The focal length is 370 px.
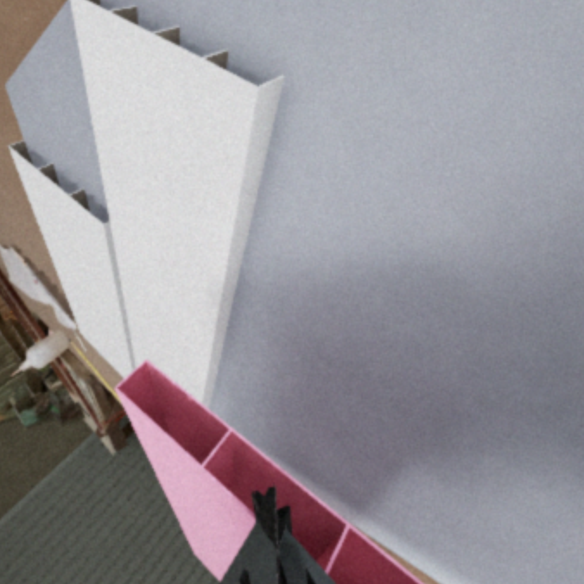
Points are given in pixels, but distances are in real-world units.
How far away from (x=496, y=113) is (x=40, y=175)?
0.310 meters

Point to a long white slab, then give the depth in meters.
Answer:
(161, 208), 0.191 meters

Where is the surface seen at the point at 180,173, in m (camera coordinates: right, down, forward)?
(-0.054, -0.057, 0.163)

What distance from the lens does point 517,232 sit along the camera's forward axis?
119 mm

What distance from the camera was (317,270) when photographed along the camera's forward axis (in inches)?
6.87

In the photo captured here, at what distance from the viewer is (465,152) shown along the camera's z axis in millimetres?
111

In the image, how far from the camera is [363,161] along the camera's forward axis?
0.129m

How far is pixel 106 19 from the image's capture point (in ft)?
0.427

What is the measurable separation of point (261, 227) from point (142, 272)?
125 mm

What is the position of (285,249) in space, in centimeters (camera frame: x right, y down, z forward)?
(-0.4, -2.1, 17.8)

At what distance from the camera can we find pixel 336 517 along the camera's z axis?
11.7 centimetres

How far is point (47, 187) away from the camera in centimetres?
27.0

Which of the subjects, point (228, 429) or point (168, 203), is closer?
point (228, 429)

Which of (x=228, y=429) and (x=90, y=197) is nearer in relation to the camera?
(x=228, y=429)

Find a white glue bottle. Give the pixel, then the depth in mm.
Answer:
(49,353), 786 mm

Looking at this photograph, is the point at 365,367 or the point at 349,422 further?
the point at 349,422

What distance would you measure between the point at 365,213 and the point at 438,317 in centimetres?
4.9

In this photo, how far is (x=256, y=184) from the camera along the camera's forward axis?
15.8 cm

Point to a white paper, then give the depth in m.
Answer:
(25, 280), 0.687 m

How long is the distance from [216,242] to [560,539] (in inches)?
8.02
